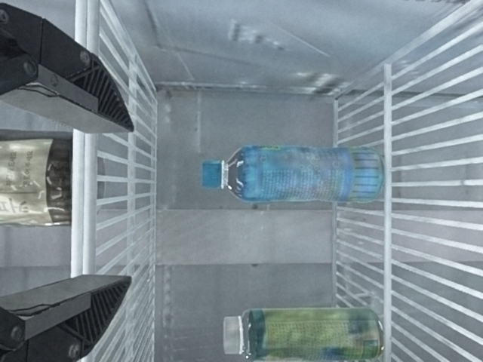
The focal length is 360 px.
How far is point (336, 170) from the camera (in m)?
0.40
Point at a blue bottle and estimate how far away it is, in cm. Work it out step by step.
Location: (284, 183)
Edges: (219, 173), (384, 174)
Size in pixels = √((384 − 219)² + (174 − 173)²) = 165 px
Real size ≈ 18.2 cm
Depth = focal length × real size / size in pixels = 360 × 18.2 / 165 = 39.7 cm
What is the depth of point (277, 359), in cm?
39.4
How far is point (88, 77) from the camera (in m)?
0.14
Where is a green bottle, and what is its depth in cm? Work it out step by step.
Location: (356, 340)
Edges: (240, 334), (383, 334)
Size in pixels = 383 − 240 = 143 px
Real size ≈ 15.8 cm
Depth = focal length × real size / size in pixels = 360 × 15.8 / 143 = 39.8 cm
